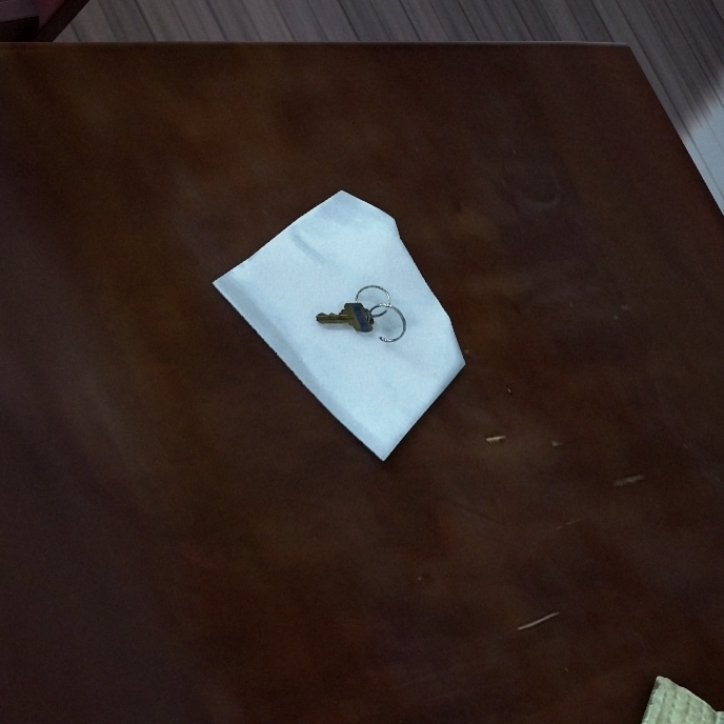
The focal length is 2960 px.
1. Is pixel (152, 604) farther from the camera than pixel (343, 128), or is it the other way around? Reply in plain English.
Pixel (343, 128) lies farther out.
2. Which is nearer to us in this shot, pixel (18, 722) or pixel (514, 527)? Reply in plain English.
Pixel (18, 722), by the look of it.
3. Say the depth of the white napkin near (284, 273). Reply in plain English.
Roughly 1.83 m from the viewpoint.
4. For this image, determine the depth of pixel (87, 629). Reply in plain English.
Somewhere near 1.56 m.
5. What distance separates the key near (357, 314) from the camera? Reply in plain English.
About 1.85 m.
6. How far away does pixel (155, 146) sit from the point where this was shot? Reply in plain English.
The camera is 1.81 m from pixel (155, 146).
7. the depth at pixel (462, 447)? Reply in plain English.
I'd estimate 1.86 m.
8. Estimate the real-world distance between pixel (514, 527) and the key near (357, 314). Reply in plain English.
Just about 0.17 m.
